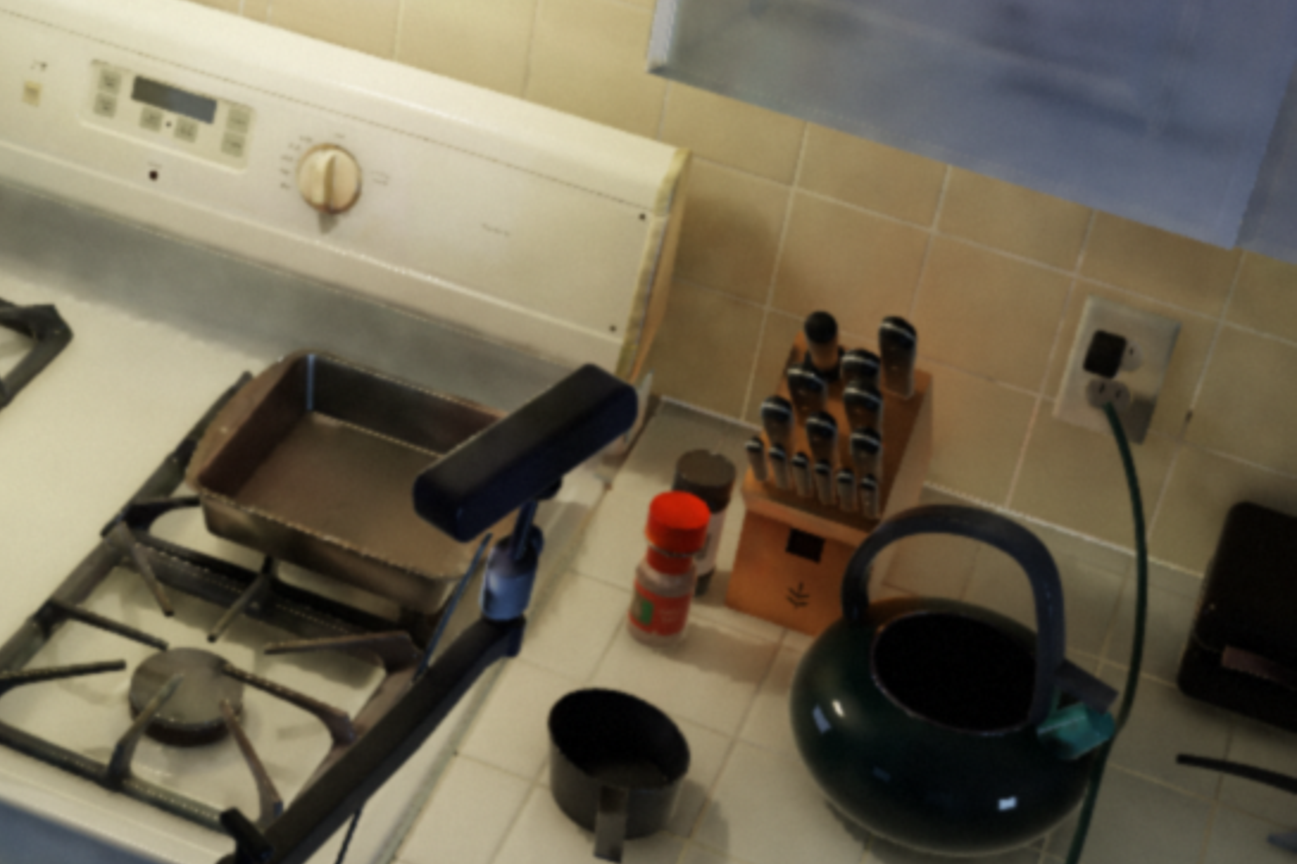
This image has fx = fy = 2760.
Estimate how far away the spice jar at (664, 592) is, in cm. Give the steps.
True size ~ 4.3 cm
Opposite edges: (633, 586), (691, 598)
Size in pixels = sqrt((691 - 633)**2 + (598 - 586)**2) = 59 px
Distance from the camera = focal length * true size / size in pixels = 2760 * 4.3 / 59 = 201.2 cm
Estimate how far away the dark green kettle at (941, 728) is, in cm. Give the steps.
True size ~ 22.5 cm
Opposite edges: (887, 837), (1037, 537)
Size in pixels = sqrt((1037 - 887)**2 + (837 - 537)**2) = 335 px
Distance from the camera = focal length * true size / size in pixels = 2760 * 22.5 / 335 = 185.4 cm
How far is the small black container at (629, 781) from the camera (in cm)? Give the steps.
True size ~ 11.2 cm
Opposite edges: (566, 694), (661, 827)
Size in pixels = sqrt((661 - 566)**2 + (827 - 694)**2) = 163 px
Distance from the camera = focal length * true size / size in pixels = 2760 * 11.2 / 163 = 189.6 cm
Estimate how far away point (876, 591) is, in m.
2.082
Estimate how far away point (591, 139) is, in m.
2.069
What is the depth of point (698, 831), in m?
1.853
